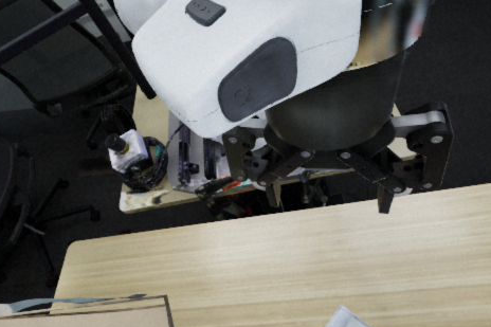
Looking at the emergency stop box at (x=125, y=151), how wide is it, in inches? Answer in JSON. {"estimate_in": 3.7}
The emergency stop box at (x=125, y=151) is how far from the camera, in inches? Answer in JSON. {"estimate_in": 27.6}
